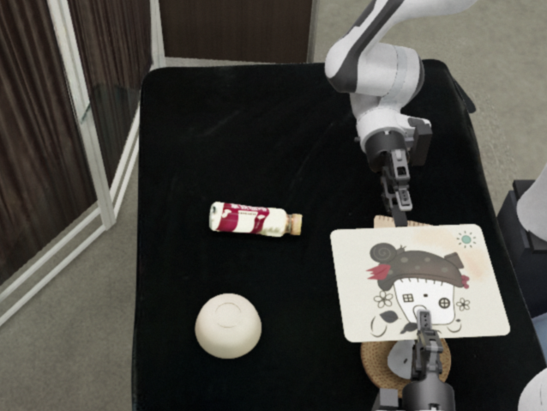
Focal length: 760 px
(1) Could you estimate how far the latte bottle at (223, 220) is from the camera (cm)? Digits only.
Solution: 145
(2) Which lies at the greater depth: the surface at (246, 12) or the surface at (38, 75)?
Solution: surface at (246, 12)
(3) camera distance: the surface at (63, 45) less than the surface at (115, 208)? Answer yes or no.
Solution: Yes.
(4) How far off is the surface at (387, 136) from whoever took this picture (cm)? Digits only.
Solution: 138
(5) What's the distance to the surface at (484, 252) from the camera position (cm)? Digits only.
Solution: 128
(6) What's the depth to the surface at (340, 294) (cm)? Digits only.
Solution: 122
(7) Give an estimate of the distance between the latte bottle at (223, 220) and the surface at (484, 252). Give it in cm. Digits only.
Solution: 48
